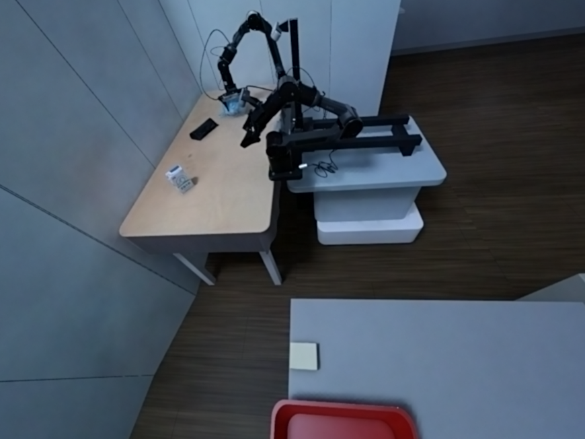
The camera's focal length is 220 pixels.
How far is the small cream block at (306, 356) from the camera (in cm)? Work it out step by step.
Real size ~ 6.3 cm
Endpoints: (289, 356), (316, 356)
Size in the image = 316 - 289 = 27 px
Distance = focal length * real size / size in the image = 220 * 6.3 / 27 = 51.3 cm
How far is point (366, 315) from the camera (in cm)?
57.1
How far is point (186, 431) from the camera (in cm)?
100.0
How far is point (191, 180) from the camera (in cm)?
99.9
